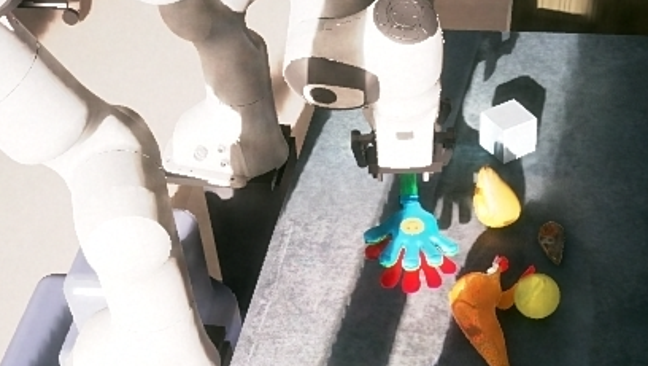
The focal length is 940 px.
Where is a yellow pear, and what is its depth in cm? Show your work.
Location: (489, 196)
Edge pixels: (476, 183), (512, 222)
Apparent size = sqrt((512 - 476)^2 + (222 - 183)^2) = 53 px
Actual size: about 8.7 cm
Depth = focal length * actual size / apparent size = 940 * 8.7 / 53 = 154.3 cm
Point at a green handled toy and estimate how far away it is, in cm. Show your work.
Location: (412, 231)
Edge pixels: (370, 259), (435, 221)
Apparent size = sqrt((435 - 370)^2 + (259 - 221)^2) = 75 px
Actual size: about 10.8 cm
Depth = focal length * actual size / apparent size = 940 * 10.8 / 75 = 135.4 cm
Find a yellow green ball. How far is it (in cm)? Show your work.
Location: (529, 301)
Edge pixels: (514, 295), (560, 295)
Apparent size = 560 - 514 = 46 px
Actual size: about 6.5 cm
Depth = focal length * actual size / apparent size = 940 * 6.5 / 46 = 132.8 cm
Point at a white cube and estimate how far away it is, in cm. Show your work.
Location: (504, 129)
Edge pixels: (479, 143), (536, 120)
Apparent size = sqrt((536 - 479)^2 + (143 - 120)^2) = 61 px
Actual size: about 11.1 cm
Depth = focal length * actual size / apparent size = 940 * 11.1 / 61 = 171.0 cm
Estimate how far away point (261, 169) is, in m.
1.620
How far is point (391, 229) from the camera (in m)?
1.312
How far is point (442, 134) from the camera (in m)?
1.212
